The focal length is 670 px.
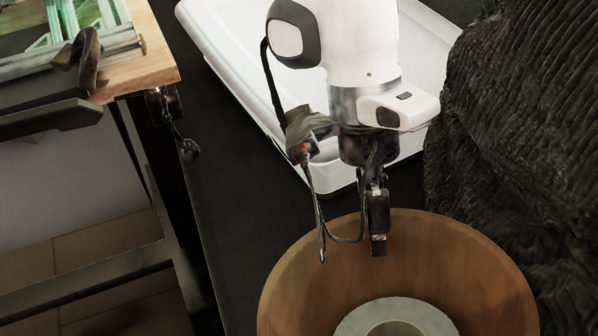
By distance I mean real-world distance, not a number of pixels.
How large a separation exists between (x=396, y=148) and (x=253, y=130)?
0.51 meters

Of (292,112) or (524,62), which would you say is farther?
(292,112)

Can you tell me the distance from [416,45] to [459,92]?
325 mm

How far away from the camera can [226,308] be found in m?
0.98

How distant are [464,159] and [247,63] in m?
0.44

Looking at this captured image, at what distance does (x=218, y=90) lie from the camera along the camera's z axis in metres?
1.37

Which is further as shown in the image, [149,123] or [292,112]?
[149,123]

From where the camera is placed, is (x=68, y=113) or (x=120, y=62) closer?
(x=68, y=113)

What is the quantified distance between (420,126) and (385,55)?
0.31m

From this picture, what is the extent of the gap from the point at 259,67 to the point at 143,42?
23.8 centimetres

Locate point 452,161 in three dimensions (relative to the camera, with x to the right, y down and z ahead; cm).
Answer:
(21.9, -0.9, 95.6)

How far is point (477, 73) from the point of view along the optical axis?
84.2cm

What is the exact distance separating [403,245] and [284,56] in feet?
0.94

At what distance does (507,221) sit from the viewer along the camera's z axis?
2.749 ft

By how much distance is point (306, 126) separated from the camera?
30.40 inches

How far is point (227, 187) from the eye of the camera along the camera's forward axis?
3.795 feet

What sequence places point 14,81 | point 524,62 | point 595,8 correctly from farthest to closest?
point 14,81, point 524,62, point 595,8

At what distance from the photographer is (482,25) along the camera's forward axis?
0.84 meters

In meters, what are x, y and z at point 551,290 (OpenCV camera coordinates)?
(0.283, 0.137, 0.750)

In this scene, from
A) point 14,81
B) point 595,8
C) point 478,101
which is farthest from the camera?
point 14,81

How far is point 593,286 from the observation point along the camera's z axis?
72.0 centimetres

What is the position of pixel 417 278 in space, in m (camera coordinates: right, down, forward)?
(0.155, 0.145, 0.874)

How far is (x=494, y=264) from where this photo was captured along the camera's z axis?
0.79 m
